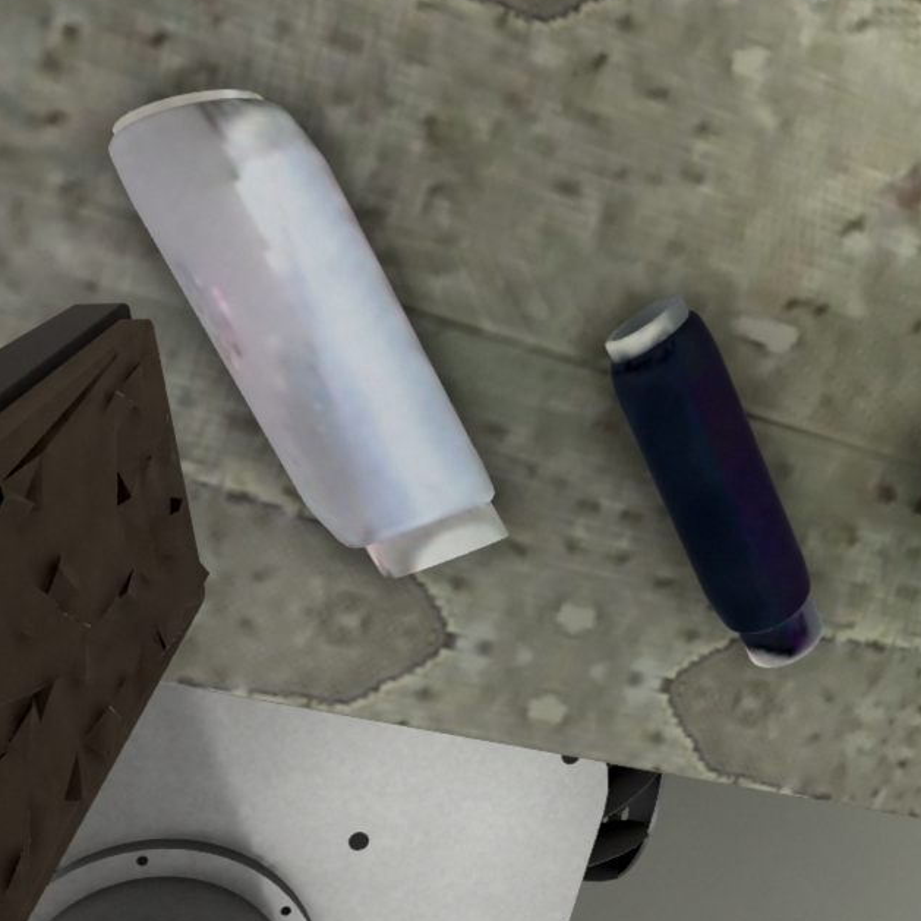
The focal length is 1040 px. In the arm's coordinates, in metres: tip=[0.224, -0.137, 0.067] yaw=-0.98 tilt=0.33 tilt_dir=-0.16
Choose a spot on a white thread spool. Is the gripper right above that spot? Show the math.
White thread spool: pixel (280, 245)
Spot straight below the gripper: (456, 383)
Offset right in the picture ≈ -0.022 m
Offset up in the picture ≈ 0.018 m
Picture right, in the arm's axes = (cos(yaw), sin(yaw)) = (cos(-0.98), sin(-0.98)) = (0.557, -0.830)
Picture up, in the arm's axes = (-sin(yaw), cos(yaw)) = (0.830, 0.557)
Move = offset right × picture right + offset up × picture up = -0.022 × (0.557, -0.830) + 0.018 × (0.830, 0.557) = (0.003, 0.028) m
New position = tip + move = (0.224, -0.137) + (0.003, 0.028) = (0.227, -0.109) m
Distance to move = √(0.003² + 0.028²) = 0.028 m
Lined up (within 0.02 m)? 0.028 ≥ 0.02, so no
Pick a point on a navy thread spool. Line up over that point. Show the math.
Navy thread spool: pixel (690, 442)
Spot straight below the gripper: (456, 383)
Offset right in the picture ≈ 0.027 m
Offset up in the picture ≈ -0.008 m
Picture right, in the arm's axes = (cos(yaw), sin(yaw)) = (cos(-0.98), sin(-0.98)) = (0.557, -0.830)
Picture up, in the arm's axes = (-sin(yaw), cos(yaw)) = (0.830, 0.557)
Move = offset right × picture right + offset up × picture up = 0.027 × (0.557, -0.830) + (-0.008) × (0.830, 0.557) = (0.008, -0.027) m
New position = tip + move = (0.224, -0.137) + (0.008, -0.027) = (0.232, -0.164) m
Distance to move = √(0.008² + (-0.027)²) = 0.028 m
Already lined up (within 0.02 m)? 0.028 ≥ 0.02, so no
